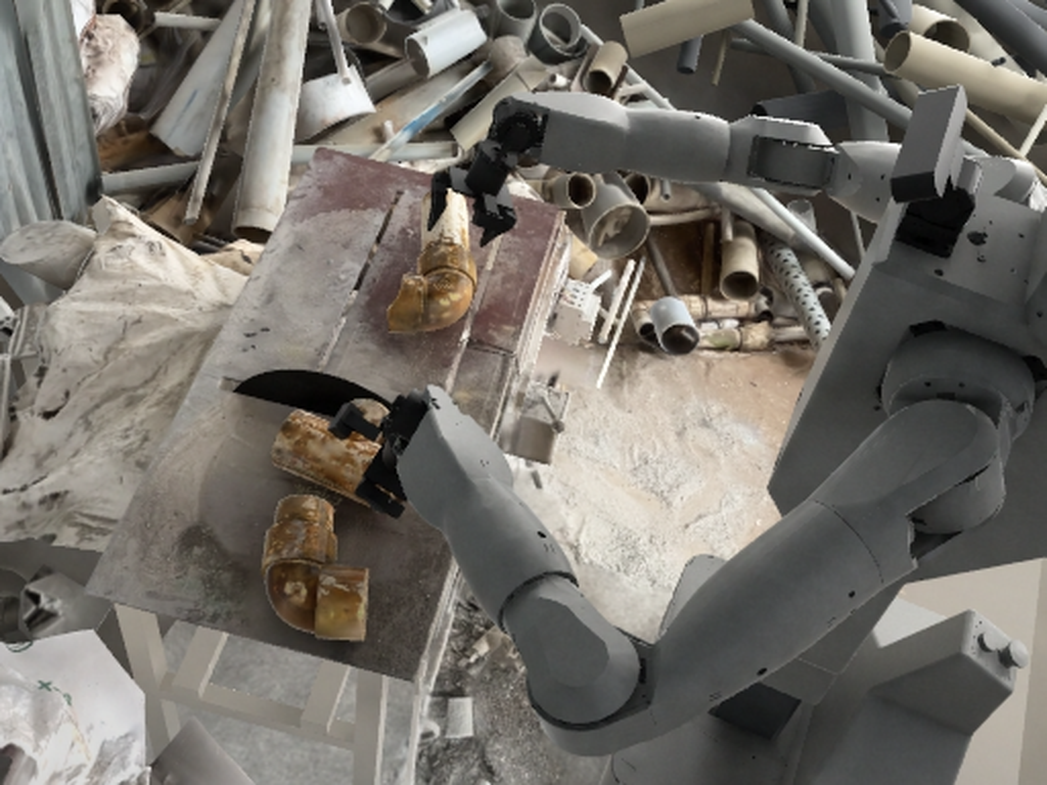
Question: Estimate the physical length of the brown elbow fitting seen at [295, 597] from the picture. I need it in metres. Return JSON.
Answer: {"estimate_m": 0.19}

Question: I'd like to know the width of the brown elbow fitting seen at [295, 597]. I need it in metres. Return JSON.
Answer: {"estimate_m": 0.13}

